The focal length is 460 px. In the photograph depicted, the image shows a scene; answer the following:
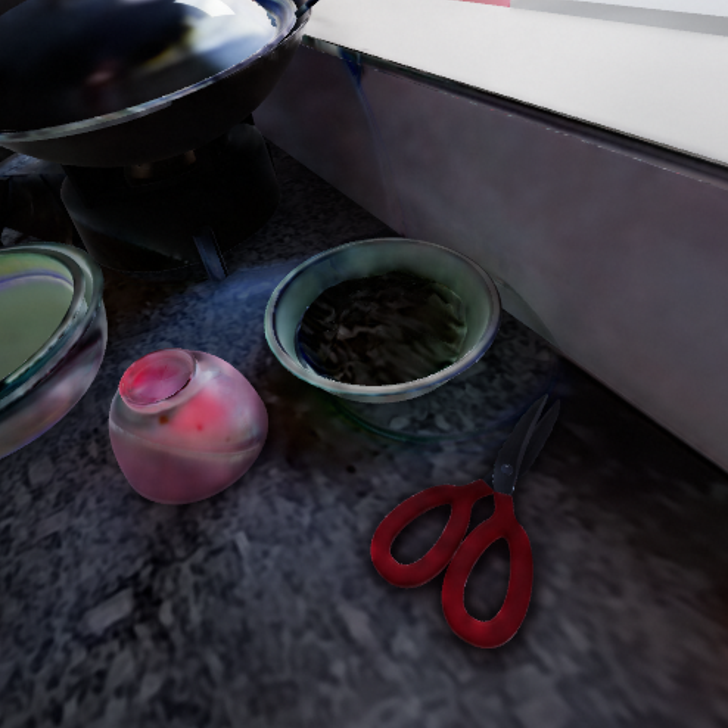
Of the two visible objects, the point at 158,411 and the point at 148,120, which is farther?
the point at 148,120

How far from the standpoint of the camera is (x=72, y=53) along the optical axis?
0.340 m

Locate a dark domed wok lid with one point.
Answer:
[83,53]

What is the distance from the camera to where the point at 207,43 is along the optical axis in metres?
0.371

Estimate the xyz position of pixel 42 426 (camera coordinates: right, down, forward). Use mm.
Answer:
(-259, 50, 350)

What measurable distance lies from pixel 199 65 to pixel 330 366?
0.266 metres

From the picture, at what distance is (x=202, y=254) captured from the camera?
485mm

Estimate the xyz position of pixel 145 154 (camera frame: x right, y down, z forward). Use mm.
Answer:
(-197, -187, 399)

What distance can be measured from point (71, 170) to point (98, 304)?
6.47 inches

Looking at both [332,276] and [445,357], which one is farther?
[332,276]

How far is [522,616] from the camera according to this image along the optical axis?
10.19 inches

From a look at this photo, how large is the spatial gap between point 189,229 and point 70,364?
0.197 m

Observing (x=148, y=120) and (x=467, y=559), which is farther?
(x=148, y=120)

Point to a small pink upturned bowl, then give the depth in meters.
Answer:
(198, 453), 0.310 meters

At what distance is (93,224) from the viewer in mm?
469

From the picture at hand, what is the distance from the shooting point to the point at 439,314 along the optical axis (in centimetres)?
39.4

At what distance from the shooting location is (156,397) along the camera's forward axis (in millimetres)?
309

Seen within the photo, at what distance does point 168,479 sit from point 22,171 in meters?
0.480

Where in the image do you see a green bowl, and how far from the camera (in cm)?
(314, 274), 42.8 cm

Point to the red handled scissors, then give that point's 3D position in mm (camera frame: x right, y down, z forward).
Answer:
(466,495), at (65, 86, 308)

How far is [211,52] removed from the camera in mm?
371
